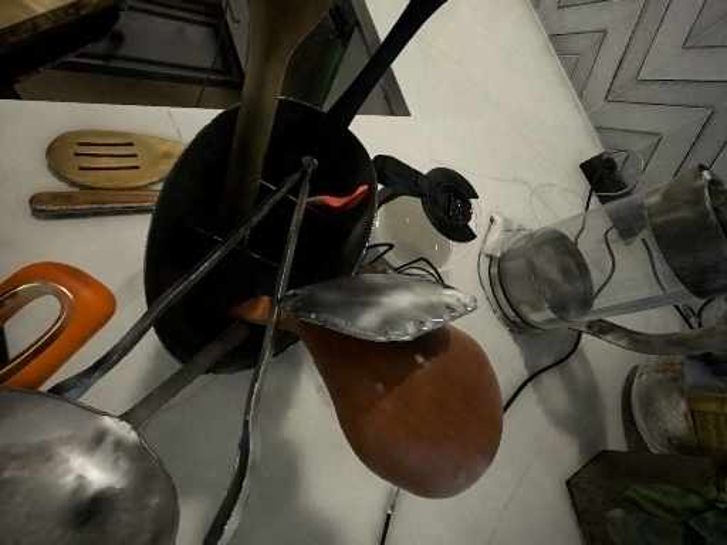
Prompt: Camera distance of the slotted spoon near (75, 197)?
A) 99.5 centimeters B) 25.5 centimeters C) 50.4 centimeters D) 12.9 centimeters
Response: B

Prompt: the depth at the transparent container near (622, 256)?
A) 287.9 centimeters B) 31.8 centimeters C) 138.1 centimeters D) 66.2 centimeters
Response: B

Prompt: Tell me the distance from the viewpoint to the metal utensil near (381, 303).
A) 10.7 centimeters B) 7.1 centimeters
Response: A

Prompt: How far is the transparent container near (622, 256) away from pixel (514, 81)?
A) 57.1 centimeters B) 27.8 centimeters
Response: A

Prompt: Estimate the distance from the camera to pixel (183, 56).
A) 89.6 centimeters B) 133.6 centimeters C) 60.1 centimeters
Response: B

Prompt: Depth estimate for pixel (179, 227), please.
A) 33.3 centimeters B) 56.6 centimeters C) 19.6 centimeters
Response: C

